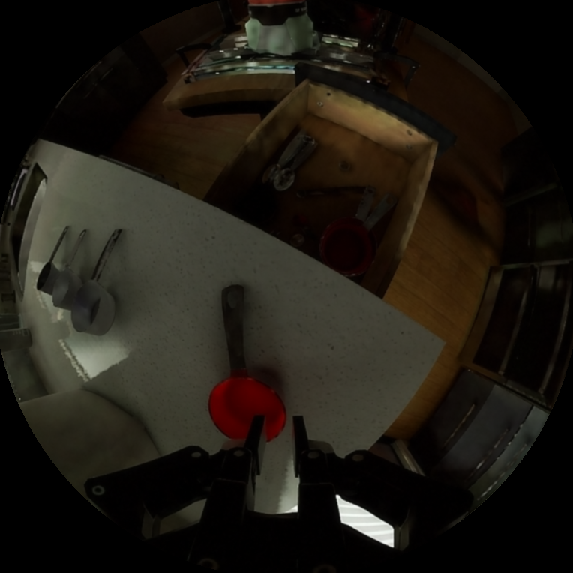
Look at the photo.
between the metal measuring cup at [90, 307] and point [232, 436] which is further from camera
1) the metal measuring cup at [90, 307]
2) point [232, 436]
1
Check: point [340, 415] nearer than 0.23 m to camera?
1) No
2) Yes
2
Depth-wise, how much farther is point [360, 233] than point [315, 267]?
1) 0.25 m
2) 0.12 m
2
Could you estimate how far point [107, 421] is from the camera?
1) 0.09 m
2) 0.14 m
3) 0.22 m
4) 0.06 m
2
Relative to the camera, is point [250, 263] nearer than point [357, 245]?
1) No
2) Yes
2
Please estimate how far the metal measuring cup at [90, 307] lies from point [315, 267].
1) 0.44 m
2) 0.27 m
2
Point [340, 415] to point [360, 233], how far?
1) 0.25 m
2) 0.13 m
1
